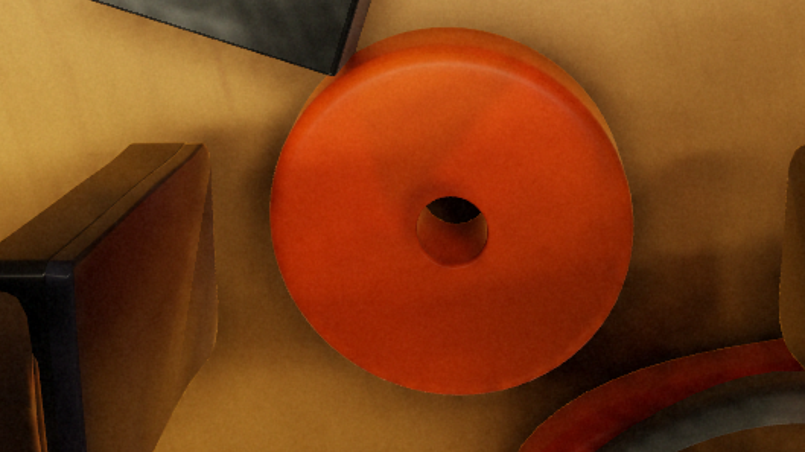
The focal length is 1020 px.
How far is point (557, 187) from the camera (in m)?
0.106
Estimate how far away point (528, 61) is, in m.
0.106
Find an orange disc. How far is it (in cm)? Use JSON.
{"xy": [454, 305], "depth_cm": 10.9}
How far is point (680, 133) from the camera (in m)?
0.116
